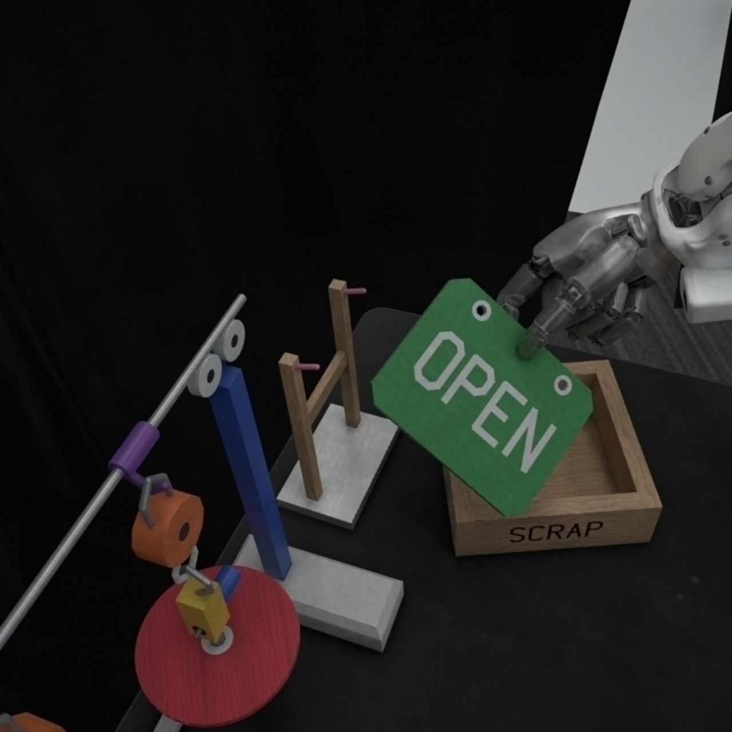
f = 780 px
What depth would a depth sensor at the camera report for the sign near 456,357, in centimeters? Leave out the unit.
62.3
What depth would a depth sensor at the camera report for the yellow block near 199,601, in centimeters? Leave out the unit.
52.8
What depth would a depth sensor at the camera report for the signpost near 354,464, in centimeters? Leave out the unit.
77.6
